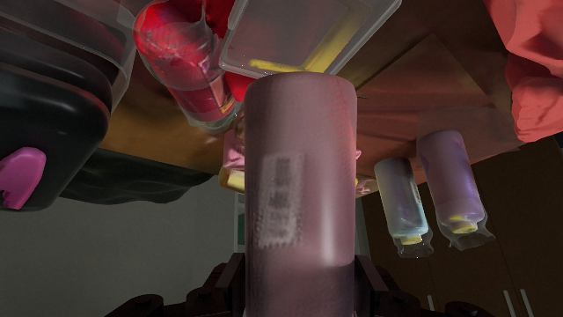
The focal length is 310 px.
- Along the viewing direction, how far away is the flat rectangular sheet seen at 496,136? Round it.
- about 41 cm
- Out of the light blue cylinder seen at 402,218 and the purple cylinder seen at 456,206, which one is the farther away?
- the light blue cylinder
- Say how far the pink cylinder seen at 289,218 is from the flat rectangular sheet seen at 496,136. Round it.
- about 40 cm
